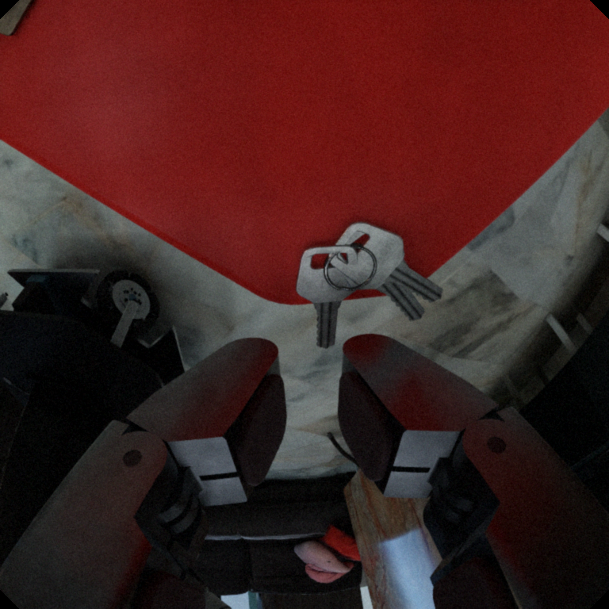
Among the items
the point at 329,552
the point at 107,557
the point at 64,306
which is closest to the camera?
the point at 107,557

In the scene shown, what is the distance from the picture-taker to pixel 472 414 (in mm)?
61

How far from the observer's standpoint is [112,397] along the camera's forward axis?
45.5 centimetres

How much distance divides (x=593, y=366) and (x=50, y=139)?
115.5 centimetres

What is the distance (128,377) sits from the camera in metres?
0.413

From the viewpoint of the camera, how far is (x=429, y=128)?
0.064 metres

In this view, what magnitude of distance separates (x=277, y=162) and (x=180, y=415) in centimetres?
7.0

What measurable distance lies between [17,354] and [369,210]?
653mm

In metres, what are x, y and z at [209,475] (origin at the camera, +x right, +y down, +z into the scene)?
(-0.026, 0.047, 0.066)

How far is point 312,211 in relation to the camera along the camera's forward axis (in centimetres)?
7.9

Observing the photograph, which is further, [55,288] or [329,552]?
[329,552]

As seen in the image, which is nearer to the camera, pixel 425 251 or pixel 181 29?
pixel 181 29

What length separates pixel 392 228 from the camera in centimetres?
8.5

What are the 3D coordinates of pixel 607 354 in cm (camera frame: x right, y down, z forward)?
(93.2, 15.5, 52.1)

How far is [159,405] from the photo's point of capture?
0.068 meters

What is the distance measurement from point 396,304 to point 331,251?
3.6 centimetres

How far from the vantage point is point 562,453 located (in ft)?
2.063
